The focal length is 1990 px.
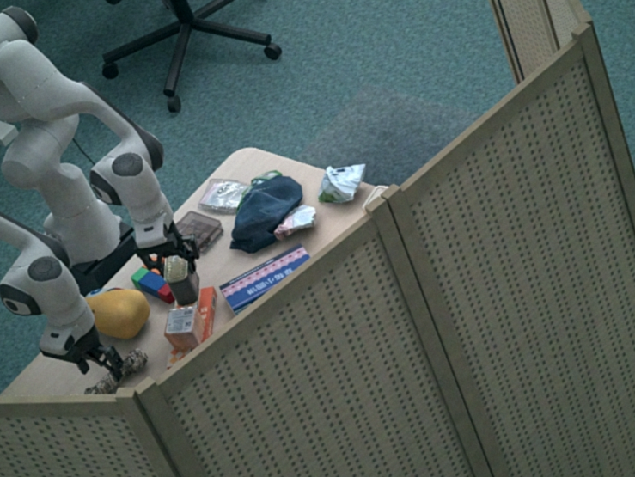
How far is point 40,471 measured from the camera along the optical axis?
3145 mm

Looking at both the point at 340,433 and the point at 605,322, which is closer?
the point at 340,433

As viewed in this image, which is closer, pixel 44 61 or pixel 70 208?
pixel 44 61

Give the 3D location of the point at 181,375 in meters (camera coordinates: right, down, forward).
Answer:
(-0.203, 0.204, 2.968)

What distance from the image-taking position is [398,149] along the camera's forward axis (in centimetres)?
594.4

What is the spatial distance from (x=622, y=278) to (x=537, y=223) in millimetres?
293

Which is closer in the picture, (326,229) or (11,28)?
(11,28)

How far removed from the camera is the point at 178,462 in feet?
9.959

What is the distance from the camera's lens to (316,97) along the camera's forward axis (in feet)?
20.512

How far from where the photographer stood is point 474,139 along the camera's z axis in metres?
3.154

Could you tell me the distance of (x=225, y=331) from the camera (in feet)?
9.807

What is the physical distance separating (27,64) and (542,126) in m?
1.437

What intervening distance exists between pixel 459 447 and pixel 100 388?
4.072ft

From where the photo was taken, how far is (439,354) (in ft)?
10.807

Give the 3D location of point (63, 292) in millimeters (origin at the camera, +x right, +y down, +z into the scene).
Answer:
(-522, 111, 4074)

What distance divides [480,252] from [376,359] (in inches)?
9.90

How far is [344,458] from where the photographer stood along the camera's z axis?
3271 millimetres

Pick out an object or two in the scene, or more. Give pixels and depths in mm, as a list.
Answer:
- dark blue cloth (254, 215): 4640 mm
- brown snack pack (190, 324): 4423 mm
